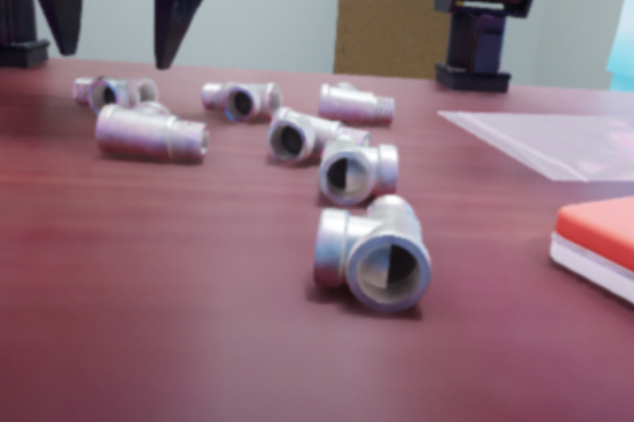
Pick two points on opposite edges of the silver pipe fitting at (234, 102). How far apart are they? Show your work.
Real size: about 5.5 cm
Edge pixels: (203, 102), (281, 102)
Size in pixels = 281 - 203 = 78 px
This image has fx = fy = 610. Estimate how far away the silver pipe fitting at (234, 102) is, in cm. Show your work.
Depth = focal length * real size / size in pixels = 610 * 5.5 / 78 = 43.0 cm
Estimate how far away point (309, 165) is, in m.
0.331
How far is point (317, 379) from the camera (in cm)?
15.3
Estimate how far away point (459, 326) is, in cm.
18.2
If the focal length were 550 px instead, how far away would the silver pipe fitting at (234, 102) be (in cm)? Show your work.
Depth = focal length * real size / size in pixels = 550 * 5.5 / 78 = 38.8 cm
